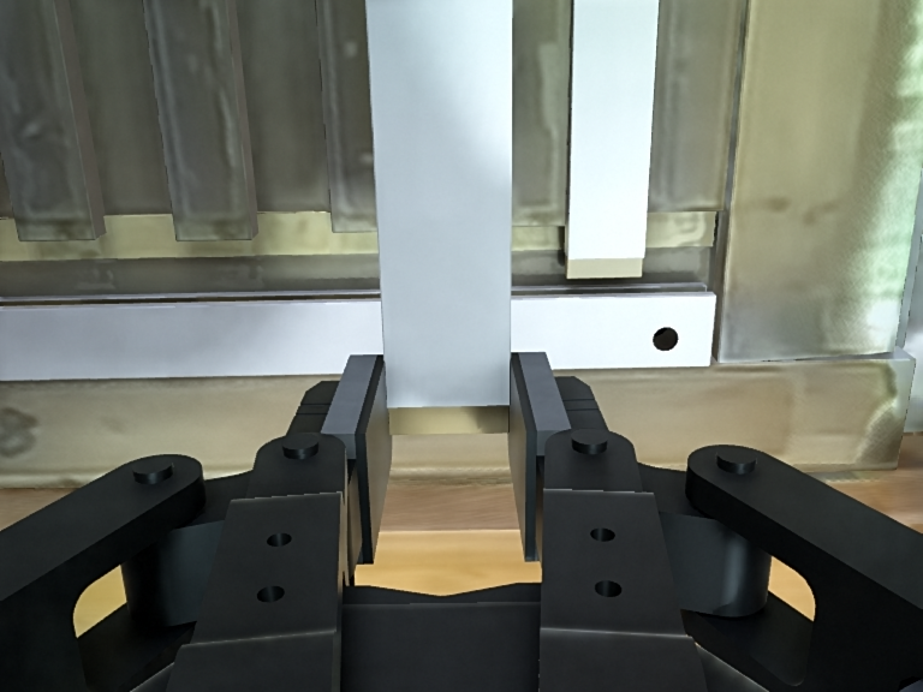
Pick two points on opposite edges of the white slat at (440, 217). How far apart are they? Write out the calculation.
Physical size ≈ 2.3 cm
Endpoints: (376, 217), (511, 217)
Size in the image = 511 - 376 = 135 px
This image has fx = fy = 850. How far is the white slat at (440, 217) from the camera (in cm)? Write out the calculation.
Distance from the camera = focal length · physical size / size in the image = 850 · 2.3 / 135 = 14.5 cm
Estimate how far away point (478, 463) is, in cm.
27.4
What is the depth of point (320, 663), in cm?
6.4
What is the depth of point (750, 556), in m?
0.107
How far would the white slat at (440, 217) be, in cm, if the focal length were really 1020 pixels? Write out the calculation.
Distance from the camera = focal length · physical size / size in the image = 1020 · 2.3 / 135 = 17.4 cm
